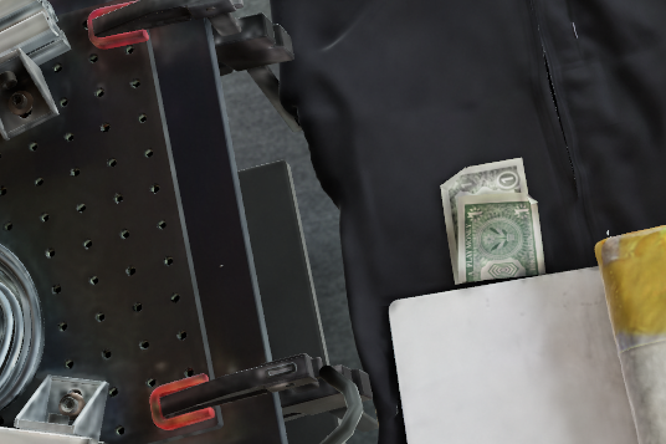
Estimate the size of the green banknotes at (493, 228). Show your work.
Actual span ~ 8.7 cm
Edges: (484, 164), (500, 278)
Span in the image = sqrt((500 - 484)**2 + (278 - 164)**2) = 115 px
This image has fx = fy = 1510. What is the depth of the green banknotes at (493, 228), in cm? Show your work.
Distance from the camera = focal length * actual span / span in the image = 1510 * 8.7 / 115 = 114.2 cm
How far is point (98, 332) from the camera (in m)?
0.979
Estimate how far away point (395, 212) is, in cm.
110.1
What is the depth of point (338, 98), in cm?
112.2
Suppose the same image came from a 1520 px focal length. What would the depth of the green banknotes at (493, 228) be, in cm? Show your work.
Distance from the camera = focal length * actual span / span in the image = 1520 * 8.7 / 115 = 115.0 cm
